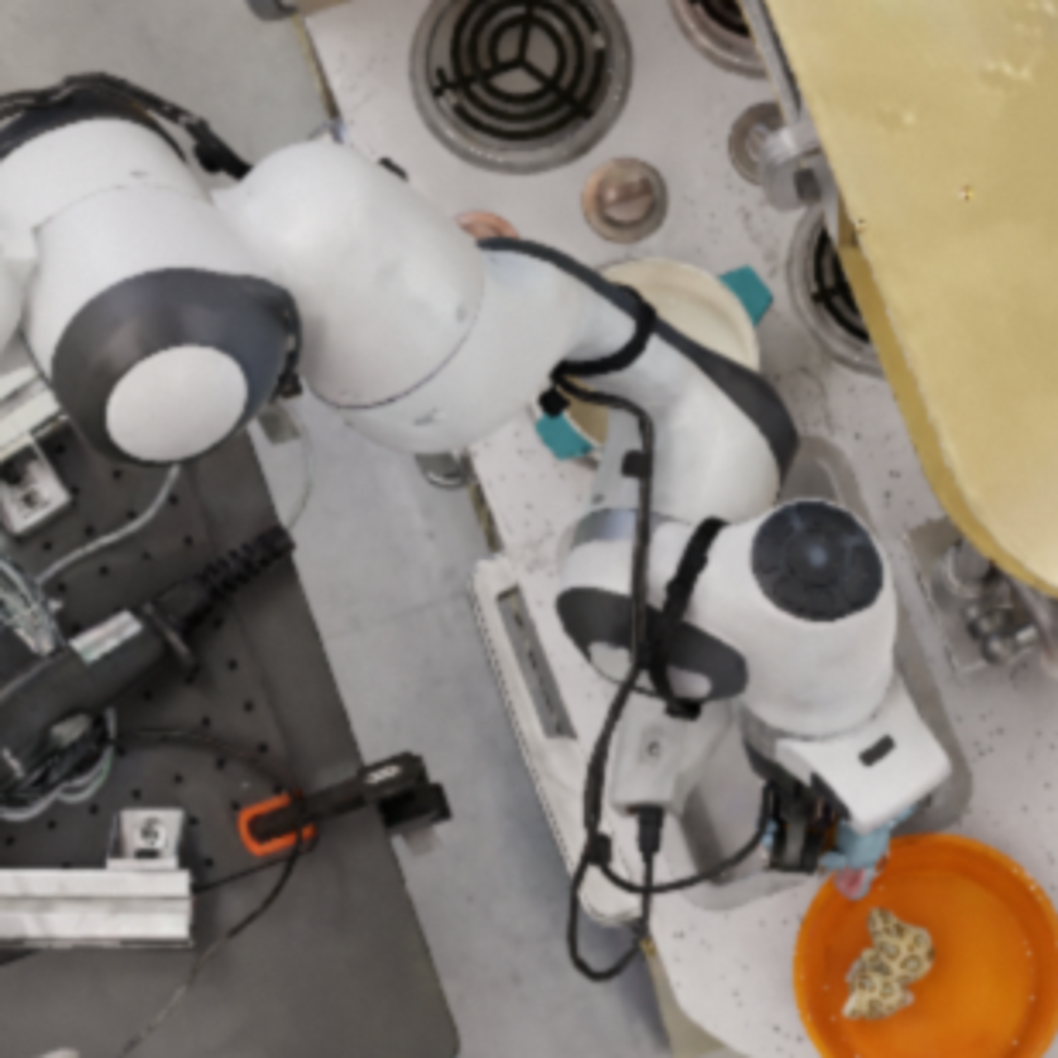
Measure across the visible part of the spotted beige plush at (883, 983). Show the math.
True size: about 6.0 cm
Opposite edges: (871, 1019), (905, 924)
Size in pixels = sqrt((905 - 871)^2 + (1019 - 924)^2) = 101 px
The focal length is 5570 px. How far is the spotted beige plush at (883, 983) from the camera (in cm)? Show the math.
Depth = focal length * true size / size in pixels = 5570 * 6.0 / 101 = 330.9 cm
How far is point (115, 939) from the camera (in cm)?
306.3
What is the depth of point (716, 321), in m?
3.333
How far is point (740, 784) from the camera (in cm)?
337.9
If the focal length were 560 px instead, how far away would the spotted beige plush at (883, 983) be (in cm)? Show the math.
Depth = focal length * true size / size in pixels = 560 * 6.0 / 101 = 33.3 cm
